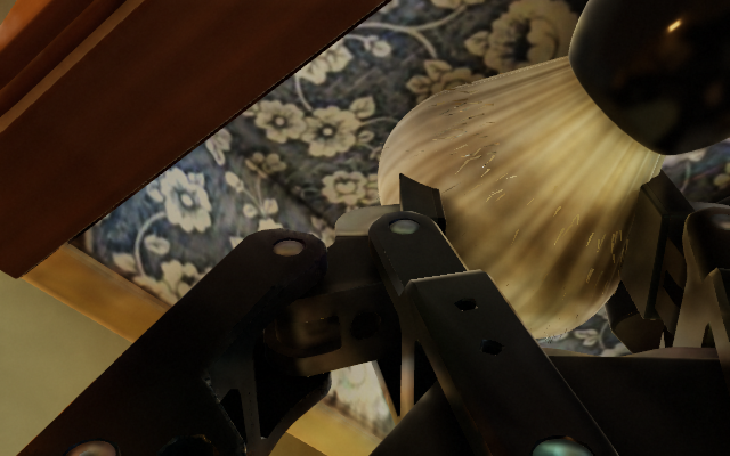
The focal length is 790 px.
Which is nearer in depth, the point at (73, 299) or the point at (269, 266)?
The point at (269, 266).
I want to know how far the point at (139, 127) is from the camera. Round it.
Around 4 inches.
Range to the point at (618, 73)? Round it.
Around 5 inches.
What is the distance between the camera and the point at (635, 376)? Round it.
Around 4 inches.
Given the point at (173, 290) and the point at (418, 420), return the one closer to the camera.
The point at (418, 420).
